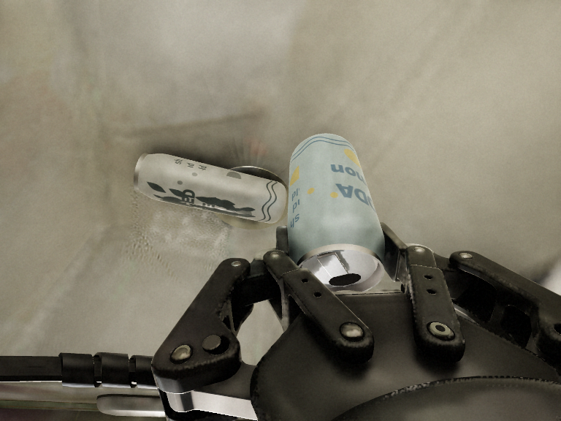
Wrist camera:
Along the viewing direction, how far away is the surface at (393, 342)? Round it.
about 7 cm
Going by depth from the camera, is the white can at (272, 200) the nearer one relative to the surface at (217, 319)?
no
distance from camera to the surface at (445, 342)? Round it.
about 6 cm
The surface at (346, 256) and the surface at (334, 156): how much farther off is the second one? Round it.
about 4 cm
